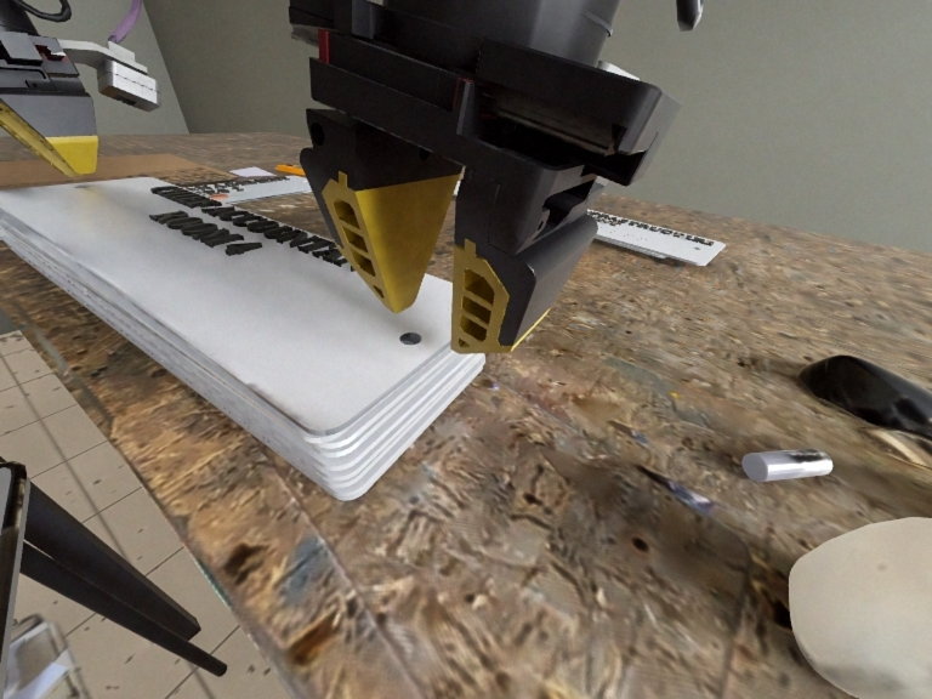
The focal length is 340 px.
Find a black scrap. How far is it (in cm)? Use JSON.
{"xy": [899, 402], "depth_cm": 20.8}
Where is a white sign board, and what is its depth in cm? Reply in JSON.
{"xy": [612, 228], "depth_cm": 50.2}
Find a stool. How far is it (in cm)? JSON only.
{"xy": [18, 550], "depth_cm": 34.9}
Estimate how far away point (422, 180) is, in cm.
12.5
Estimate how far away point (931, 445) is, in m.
0.20
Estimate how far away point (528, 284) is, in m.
0.09
